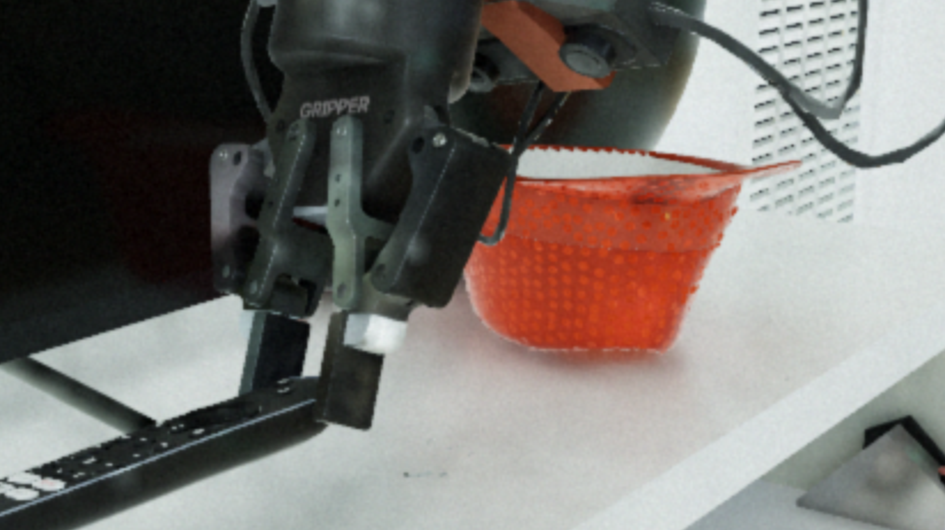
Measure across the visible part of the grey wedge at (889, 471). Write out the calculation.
True size ≈ 7.2 cm
Endpoints: (876, 525), (901, 426)
Size in the image = √((901 − 876)² + (525 − 426)²) = 102 px
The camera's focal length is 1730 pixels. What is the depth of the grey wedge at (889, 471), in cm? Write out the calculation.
Depth = focal length × true size ÷ size in the image = 1730 × 7.2 ÷ 102 = 122.1 cm
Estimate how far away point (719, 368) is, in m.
0.90
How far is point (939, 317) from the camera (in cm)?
104.3
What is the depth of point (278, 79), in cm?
90.6
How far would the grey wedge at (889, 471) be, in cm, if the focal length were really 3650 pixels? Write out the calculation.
Depth = focal length × true size ÷ size in the image = 3650 × 7.2 ÷ 102 = 257.6 cm
